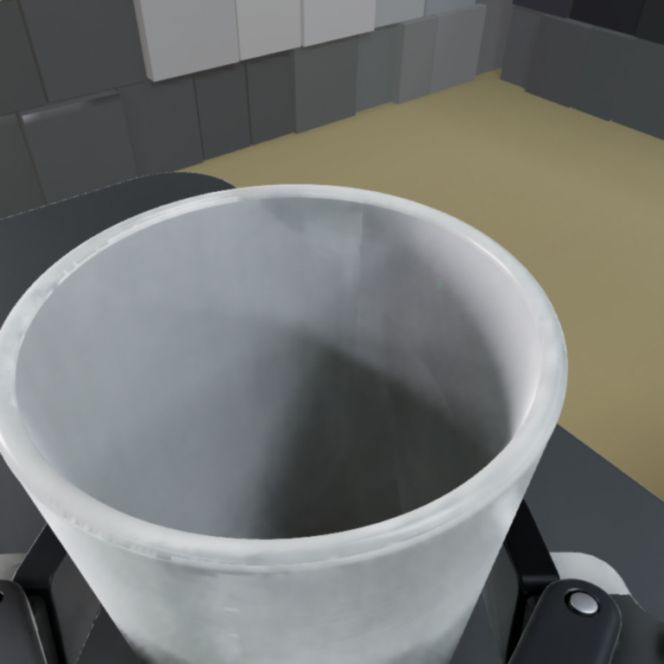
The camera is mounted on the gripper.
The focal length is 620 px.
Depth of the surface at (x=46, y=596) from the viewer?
10.2 centimetres

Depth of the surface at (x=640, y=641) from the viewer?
9.4 centimetres

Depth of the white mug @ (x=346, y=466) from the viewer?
17.1 centimetres

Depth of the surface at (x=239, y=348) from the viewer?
14.6 centimetres

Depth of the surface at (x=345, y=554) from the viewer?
6.4 centimetres

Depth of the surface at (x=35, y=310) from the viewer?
9.7 centimetres

